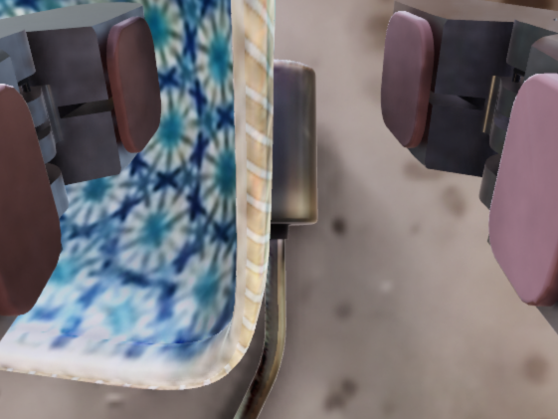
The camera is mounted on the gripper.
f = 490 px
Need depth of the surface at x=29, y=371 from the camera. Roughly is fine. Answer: 18 cm.
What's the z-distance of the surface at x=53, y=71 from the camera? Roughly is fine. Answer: 10 cm.
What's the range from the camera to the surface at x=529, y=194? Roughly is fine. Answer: 7 cm.
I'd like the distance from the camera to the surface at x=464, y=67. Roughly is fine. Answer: 10 cm.
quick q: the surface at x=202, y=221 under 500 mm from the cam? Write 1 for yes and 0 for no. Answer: 1
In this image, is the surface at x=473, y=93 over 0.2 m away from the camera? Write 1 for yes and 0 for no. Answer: 0
